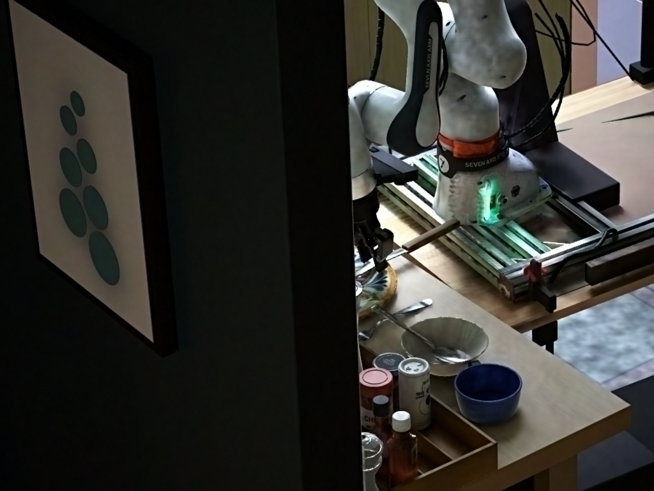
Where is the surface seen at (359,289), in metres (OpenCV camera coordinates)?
(0.051, 0.069, 3.783)

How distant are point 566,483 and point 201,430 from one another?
66.3 centimetres

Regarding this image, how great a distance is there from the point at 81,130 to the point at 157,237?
0.675 ft

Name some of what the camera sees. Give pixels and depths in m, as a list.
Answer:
- white spice canister (418,383): 3.722 m
- reddish-brown bottle (407,441): 3.570 m
- metal spoon (437,353): 3.931 m
- utensil (427,236): 4.241 m
- blue bowl (487,389): 3.868 m

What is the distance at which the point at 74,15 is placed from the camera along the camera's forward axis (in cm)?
348.2

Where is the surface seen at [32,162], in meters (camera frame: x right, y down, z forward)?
(-0.459, -0.129, 3.728)

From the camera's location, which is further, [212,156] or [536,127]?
[536,127]

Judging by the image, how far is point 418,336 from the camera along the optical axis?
393.8cm

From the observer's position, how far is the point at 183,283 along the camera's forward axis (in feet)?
11.502

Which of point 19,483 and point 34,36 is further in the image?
point 19,483

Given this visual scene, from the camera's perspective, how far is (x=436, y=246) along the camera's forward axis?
438.4cm

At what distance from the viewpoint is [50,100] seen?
3594 millimetres

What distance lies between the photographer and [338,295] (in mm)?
3297

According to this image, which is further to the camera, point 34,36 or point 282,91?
point 34,36

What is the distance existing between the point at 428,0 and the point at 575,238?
0.644 meters

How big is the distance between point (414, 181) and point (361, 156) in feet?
1.910

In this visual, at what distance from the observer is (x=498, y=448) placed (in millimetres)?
3738

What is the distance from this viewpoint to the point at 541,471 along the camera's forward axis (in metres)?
3.898
